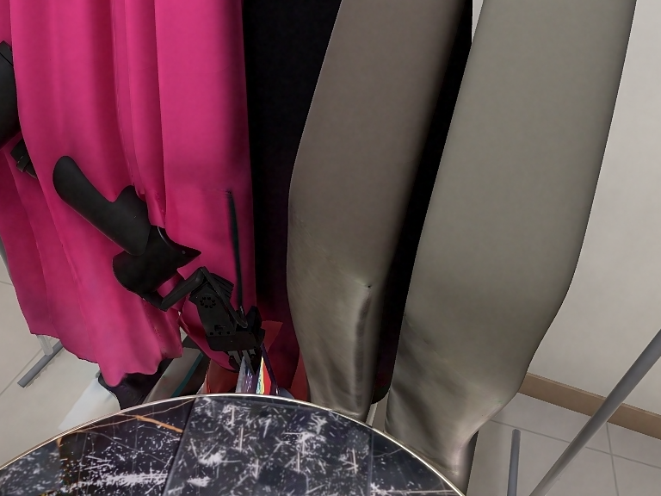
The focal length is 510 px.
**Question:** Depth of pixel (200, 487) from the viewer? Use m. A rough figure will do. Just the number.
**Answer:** 0.6

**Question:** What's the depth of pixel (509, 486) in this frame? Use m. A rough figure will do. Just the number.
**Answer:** 1.4

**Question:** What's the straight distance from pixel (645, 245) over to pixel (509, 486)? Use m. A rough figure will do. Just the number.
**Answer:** 0.7

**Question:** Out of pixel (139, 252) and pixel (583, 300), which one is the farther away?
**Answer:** pixel (583, 300)

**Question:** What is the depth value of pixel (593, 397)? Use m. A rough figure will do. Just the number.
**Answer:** 1.6

